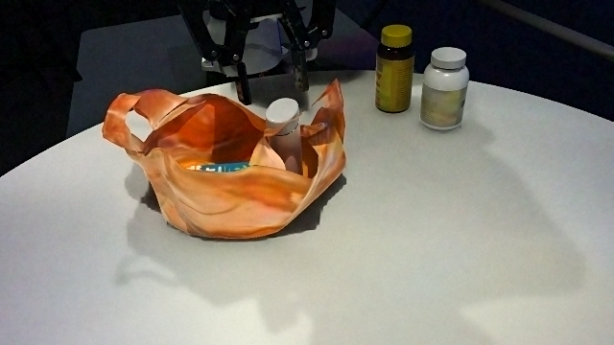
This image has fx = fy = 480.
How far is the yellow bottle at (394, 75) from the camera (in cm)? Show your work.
Actual size ≈ 9.3 cm
Edge pixels: (393, 113), (395, 47)
Apparent size = √((395 − 393)² + (113 − 47)²) = 66 px
Depth = focal length × actual size ÷ apparent size = 480 × 9.3 ÷ 66 = 67.6 cm
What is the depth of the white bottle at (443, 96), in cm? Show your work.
Actual size ≈ 8.2 cm
Edge pixels: (441, 131), (446, 69)
Apparent size = √((446 − 441)² + (131 − 69)²) = 62 px
Depth = focal length × actual size ÷ apparent size = 480 × 8.2 ÷ 62 = 63.5 cm
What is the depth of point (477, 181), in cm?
54.0
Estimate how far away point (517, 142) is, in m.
0.60
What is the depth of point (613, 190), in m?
0.52
